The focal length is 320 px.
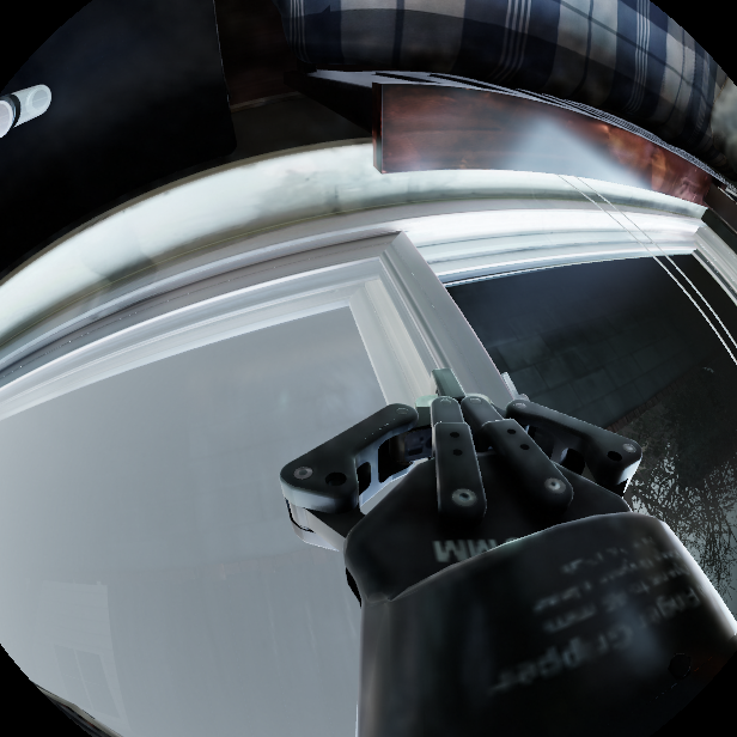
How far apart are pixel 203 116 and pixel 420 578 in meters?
0.458

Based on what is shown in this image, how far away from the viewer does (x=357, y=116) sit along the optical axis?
226 mm

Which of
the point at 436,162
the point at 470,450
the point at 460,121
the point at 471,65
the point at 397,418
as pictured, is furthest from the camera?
the point at 471,65

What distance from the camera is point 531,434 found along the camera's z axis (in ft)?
0.402

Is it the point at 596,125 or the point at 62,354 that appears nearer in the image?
the point at 596,125

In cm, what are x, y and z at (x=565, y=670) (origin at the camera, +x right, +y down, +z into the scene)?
(2.1, 3.3, 1.8)

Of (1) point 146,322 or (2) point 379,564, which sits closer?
(2) point 379,564

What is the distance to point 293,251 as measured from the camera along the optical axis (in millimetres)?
251

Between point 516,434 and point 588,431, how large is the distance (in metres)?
0.034

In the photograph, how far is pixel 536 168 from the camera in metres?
0.200

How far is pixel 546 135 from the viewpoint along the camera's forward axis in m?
0.174

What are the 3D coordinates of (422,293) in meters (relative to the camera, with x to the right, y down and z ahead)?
(0.038, -0.053, 0.218)

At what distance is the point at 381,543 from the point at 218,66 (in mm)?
452

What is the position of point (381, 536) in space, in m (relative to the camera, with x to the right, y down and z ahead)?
(0.003, 0.039, 0.068)

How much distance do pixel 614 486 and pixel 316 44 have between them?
552 mm

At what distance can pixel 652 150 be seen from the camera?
0.186 meters

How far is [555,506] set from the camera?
2.53 inches

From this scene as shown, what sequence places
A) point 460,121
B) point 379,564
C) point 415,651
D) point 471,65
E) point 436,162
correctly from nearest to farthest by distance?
point 415,651 → point 379,564 → point 460,121 → point 436,162 → point 471,65

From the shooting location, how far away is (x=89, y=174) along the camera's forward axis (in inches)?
9.64

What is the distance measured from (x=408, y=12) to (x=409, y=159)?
0.980ft

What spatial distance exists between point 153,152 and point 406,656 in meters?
0.482

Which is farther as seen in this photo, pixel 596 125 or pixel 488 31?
pixel 488 31

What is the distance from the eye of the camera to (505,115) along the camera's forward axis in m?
0.158
